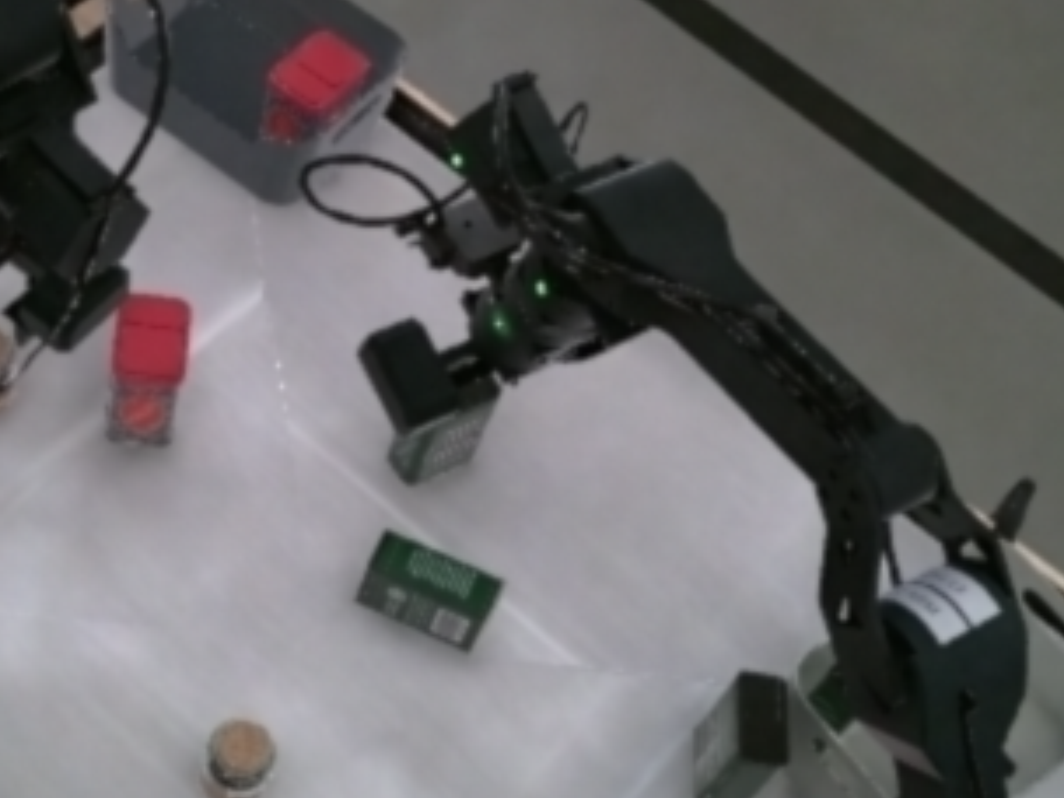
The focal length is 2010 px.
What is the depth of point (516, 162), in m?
1.080
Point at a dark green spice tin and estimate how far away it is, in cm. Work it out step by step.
Pixel: (435, 579)
Opposite edges: (367, 562), (490, 619)
Apparent span = √((490 − 367)² + (619 − 562)²) = 136 px
True span ≈ 8.1 cm
Distance = focal length × true span / apparent span = 2010 × 8.1 / 136 = 119.7 cm
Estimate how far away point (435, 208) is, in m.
1.131
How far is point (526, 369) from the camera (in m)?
1.161
